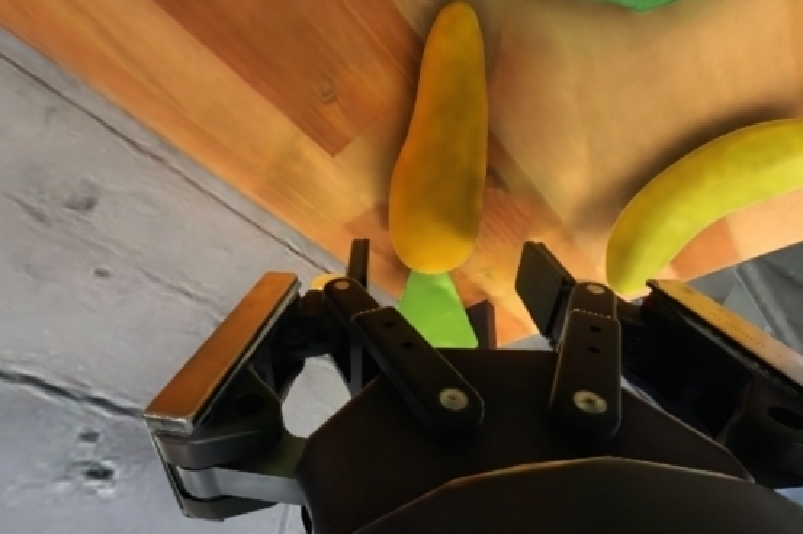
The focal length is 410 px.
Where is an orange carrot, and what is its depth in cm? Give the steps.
Pixel: (418, 202)
Endpoints: (393, 171), (484, 176)
Apparent span = sqrt((484 - 393)^2 + (176 - 171)^2) = 91 px
Real span: about 3.7 cm
Depth = focal length * real span / apparent span = 410 * 3.7 / 91 = 16.7 cm
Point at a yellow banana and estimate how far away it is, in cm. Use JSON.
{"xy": [675, 196], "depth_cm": 16.4}
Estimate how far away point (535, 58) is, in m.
0.147
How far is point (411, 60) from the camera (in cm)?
15.0
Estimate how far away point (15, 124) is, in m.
0.142
